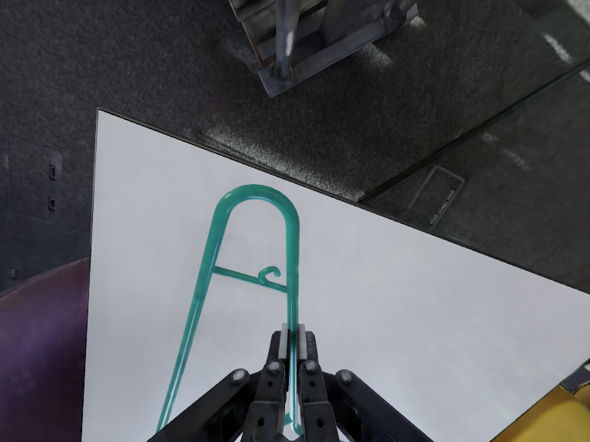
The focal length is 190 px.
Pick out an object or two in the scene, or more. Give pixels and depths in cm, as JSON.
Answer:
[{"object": "green coat hanger", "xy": [238, 194], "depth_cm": 9.1}]

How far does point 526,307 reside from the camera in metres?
0.26

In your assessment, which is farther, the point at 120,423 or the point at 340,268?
the point at 120,423

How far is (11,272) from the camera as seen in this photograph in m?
0.94

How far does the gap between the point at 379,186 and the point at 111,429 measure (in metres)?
0.94

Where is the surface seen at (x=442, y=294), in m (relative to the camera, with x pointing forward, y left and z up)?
(0.241, -0.191, -0.095)

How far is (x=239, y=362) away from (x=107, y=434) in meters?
0.24

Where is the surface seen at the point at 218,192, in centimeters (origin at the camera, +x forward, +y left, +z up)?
(17.3, 7.1, 2.7)

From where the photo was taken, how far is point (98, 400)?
0.828ft

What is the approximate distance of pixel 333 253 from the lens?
20.6 cm

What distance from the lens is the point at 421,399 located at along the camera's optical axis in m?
0.32

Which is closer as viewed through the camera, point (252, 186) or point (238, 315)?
point (252, 186)

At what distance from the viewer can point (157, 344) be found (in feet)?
0.75

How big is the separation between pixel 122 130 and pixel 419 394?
0.53 meters

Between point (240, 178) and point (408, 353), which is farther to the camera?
point (408, 353)

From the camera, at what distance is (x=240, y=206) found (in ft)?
0.59

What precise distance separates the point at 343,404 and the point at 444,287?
222 millimetres

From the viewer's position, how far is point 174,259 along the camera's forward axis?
192 millimetres
